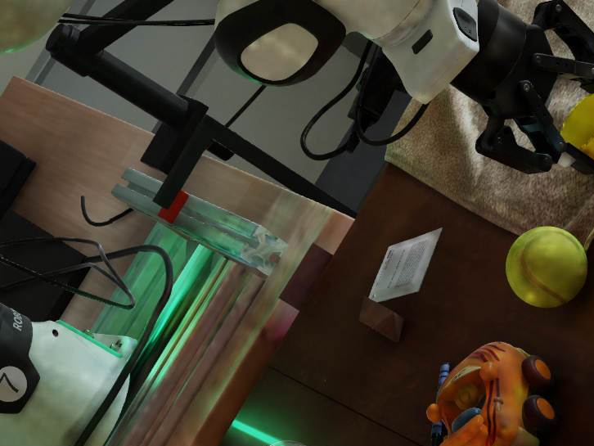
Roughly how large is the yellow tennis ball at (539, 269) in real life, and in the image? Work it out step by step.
Physical size ≈ 6.4 cm
Edge pixels: (509, 285), (583, 248)
Apparent size = √((583 - 509)² + (285 - 248)²) = 83 px
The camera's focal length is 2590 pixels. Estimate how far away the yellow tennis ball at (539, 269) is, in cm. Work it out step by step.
Depth = focal length · physical size / apparent size = 2590 · 6.4 / 83 = 199.7 cm
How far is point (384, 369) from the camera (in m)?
2.240
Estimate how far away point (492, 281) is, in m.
2.170
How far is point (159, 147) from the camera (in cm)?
285.7
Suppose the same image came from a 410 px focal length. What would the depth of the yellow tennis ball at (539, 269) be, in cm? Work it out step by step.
Depth = focal length · physical size / apparent size = 410 · 6.4 / 83 = 31.6 cm
